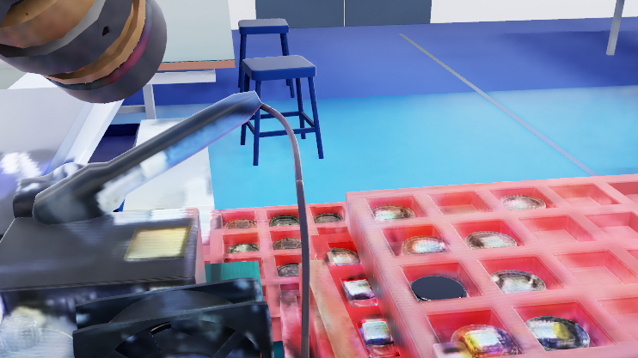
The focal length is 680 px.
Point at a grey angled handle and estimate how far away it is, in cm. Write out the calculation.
Pixel: (85, 200)
Edge pixels: (34, 220), (258, 108)
Apparent size = √((258 − 34)² + (220 − 108)²) = 250 px
Actual size ≈ 20.0 cm
Depth = focal length × actual size ÷ apparent size = 680 × 20.0 ÷ 250 = 54.4 cm
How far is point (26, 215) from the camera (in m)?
0.561
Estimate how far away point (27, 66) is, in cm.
22.1
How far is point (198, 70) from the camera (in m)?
1.686
